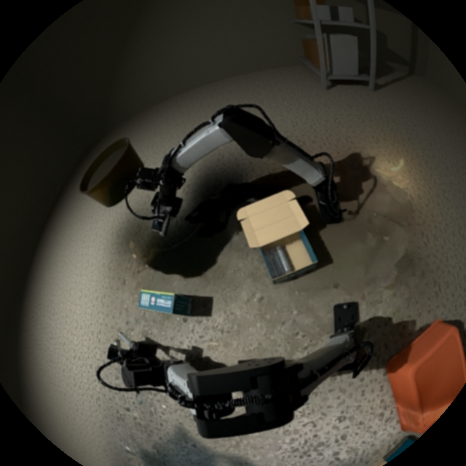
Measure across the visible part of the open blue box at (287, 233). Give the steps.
Physical size ≈ 16.7 cm
Endpoints: (255, 247), (307, 225)
Size in pixels = √((307 − 255)² + (247 − 225)²) = 56 px
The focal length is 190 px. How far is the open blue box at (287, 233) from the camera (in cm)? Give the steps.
Depth = focal length × physical size / size in pixels = 190 × 16.7 / 56 = 56.7 cm
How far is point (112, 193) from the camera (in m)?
0.932
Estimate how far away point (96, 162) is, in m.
1.062
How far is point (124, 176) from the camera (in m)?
0.927
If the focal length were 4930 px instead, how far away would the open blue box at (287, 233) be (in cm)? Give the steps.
Depth = focal length × physical size / size in pixels = 4930 × 16.7 / 56 = 1470.2 cm
